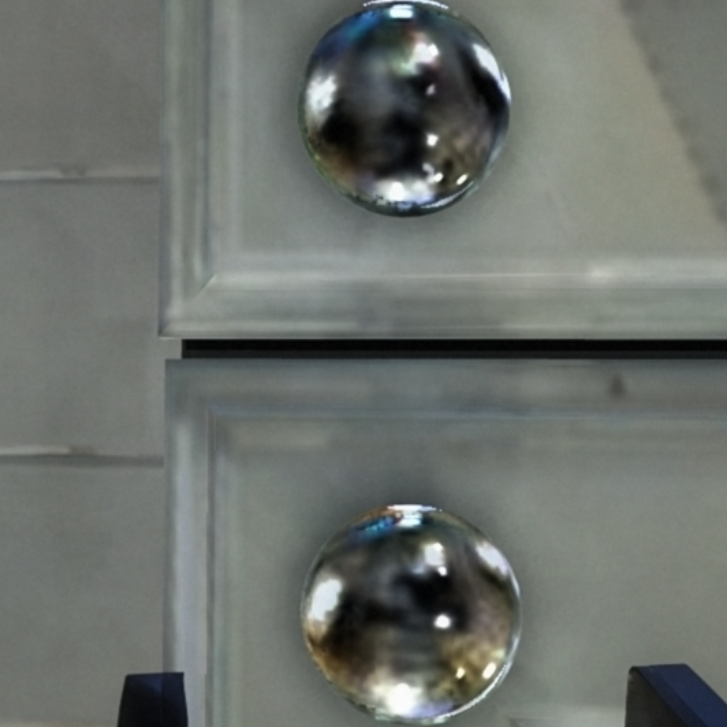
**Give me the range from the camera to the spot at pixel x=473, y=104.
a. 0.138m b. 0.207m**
b. 0.207m

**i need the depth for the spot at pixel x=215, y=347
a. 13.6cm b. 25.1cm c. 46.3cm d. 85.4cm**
b. 25.1cm

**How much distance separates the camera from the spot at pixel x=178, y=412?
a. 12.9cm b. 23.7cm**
b. 23.7cm

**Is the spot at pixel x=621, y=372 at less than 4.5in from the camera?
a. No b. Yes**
a. No

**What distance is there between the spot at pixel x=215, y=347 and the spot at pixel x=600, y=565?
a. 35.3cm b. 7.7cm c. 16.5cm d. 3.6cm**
b. 7.7cm

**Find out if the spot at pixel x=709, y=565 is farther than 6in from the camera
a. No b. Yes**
b. Yes

